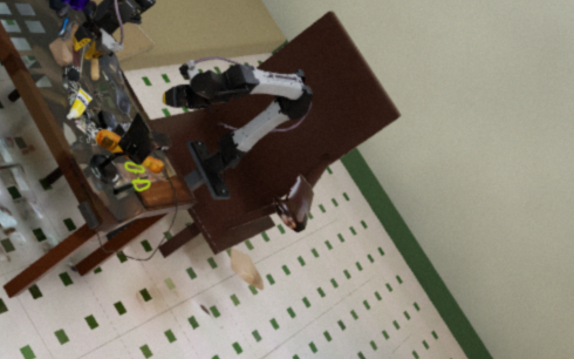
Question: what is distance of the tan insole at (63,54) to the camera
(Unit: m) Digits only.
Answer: 2.99

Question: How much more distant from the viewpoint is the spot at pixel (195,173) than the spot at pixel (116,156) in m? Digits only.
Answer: 0.49

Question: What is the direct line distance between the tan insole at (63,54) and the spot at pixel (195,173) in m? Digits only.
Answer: 0.59

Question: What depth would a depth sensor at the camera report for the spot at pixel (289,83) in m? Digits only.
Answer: 3.02

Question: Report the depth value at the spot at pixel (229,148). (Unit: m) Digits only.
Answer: 3.21

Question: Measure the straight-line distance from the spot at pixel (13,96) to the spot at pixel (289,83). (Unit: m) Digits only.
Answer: 1.03

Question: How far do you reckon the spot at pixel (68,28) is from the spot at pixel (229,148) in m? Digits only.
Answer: 0.60

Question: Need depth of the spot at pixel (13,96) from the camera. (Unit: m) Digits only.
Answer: 3.47

